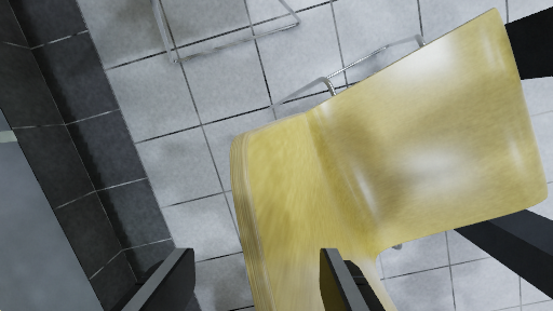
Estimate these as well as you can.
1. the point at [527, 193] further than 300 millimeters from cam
yes
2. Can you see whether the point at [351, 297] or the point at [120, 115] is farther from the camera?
the point at [120, 115]
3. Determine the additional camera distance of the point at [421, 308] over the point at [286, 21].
251 millimeters
